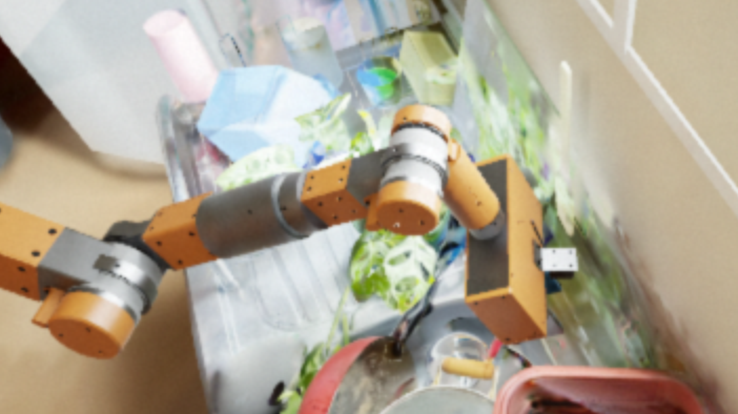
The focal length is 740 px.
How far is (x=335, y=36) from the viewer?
243.6 cm

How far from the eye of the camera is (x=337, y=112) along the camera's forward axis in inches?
34.62

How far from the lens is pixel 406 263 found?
742 millimetres

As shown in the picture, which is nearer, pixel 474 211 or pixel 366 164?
pixel 366 164

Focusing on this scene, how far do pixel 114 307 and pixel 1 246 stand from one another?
104 millimetres

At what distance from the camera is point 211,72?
4.217ft

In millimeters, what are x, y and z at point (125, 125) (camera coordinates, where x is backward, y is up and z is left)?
(-2397, 242, 728)

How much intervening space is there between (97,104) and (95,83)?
10.4 centimetres

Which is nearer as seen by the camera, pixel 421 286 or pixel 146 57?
pixel 421 286

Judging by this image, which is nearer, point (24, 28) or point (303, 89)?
point (303, 89)

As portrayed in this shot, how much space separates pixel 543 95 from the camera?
0.908 m

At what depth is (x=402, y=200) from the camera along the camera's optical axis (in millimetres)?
518

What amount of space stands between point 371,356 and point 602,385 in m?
0.378

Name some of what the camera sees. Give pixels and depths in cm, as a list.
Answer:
- pale yellow-green tub (438, 70): 119.5 cm
- pink tumbler (179, 32): 122.8 cm

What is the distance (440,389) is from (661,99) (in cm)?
52.1

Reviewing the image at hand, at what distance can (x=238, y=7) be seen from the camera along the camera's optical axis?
1.973m

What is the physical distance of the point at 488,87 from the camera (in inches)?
42.12

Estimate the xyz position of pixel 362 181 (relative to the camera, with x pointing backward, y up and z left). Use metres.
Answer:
(-0.559, 0.018, 0.003)
